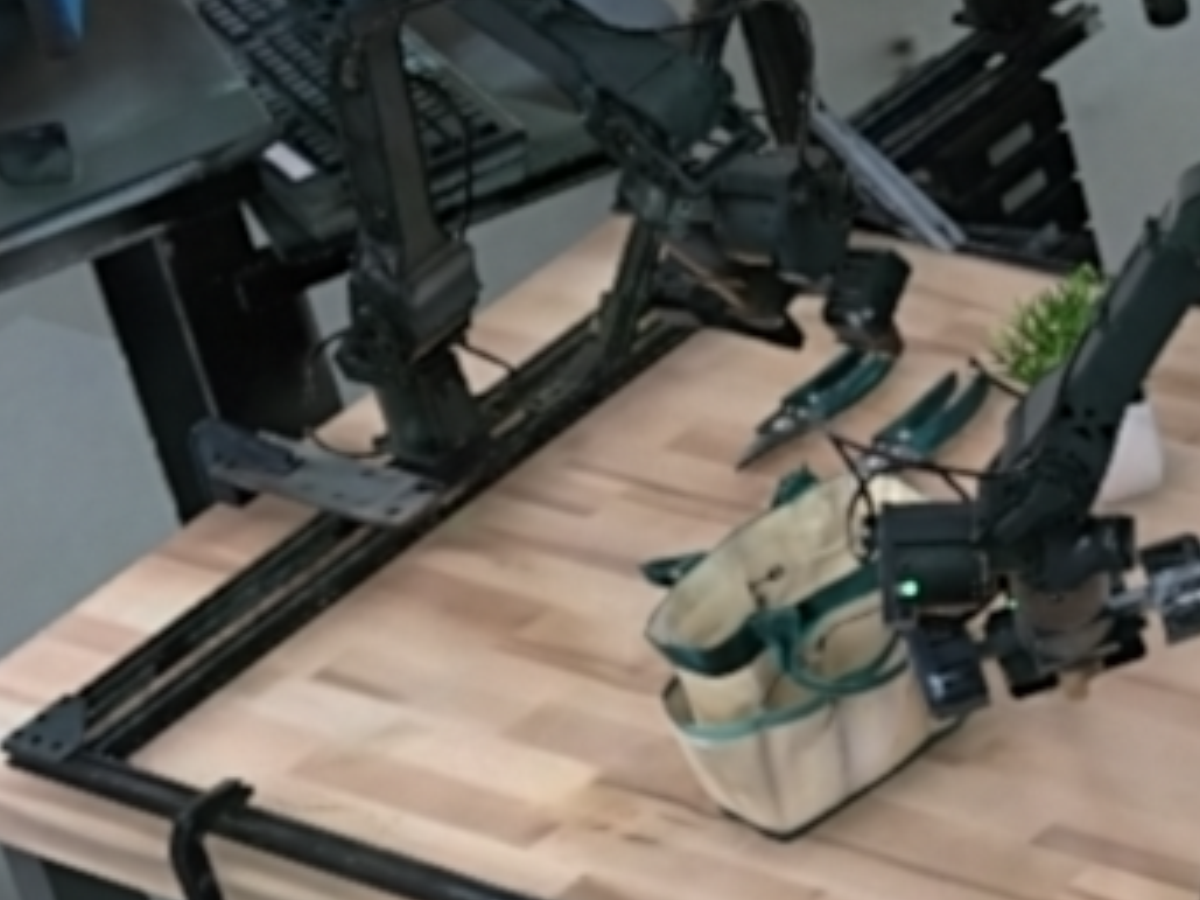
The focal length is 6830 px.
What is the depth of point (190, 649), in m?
4.465
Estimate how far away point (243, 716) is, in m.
4.389
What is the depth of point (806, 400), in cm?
455.1
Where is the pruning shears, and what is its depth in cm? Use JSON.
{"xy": [823, 404], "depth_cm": 453.1}
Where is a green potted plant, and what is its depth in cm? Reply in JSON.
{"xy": [1047, 348], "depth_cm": 431.1}
